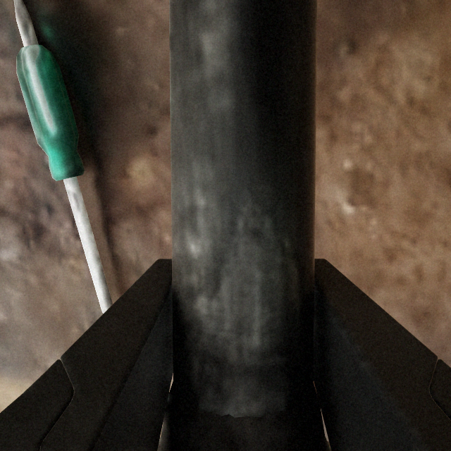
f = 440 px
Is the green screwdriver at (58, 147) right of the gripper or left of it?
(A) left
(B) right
A

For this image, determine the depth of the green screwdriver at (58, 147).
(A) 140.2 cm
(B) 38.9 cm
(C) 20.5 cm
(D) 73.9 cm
C

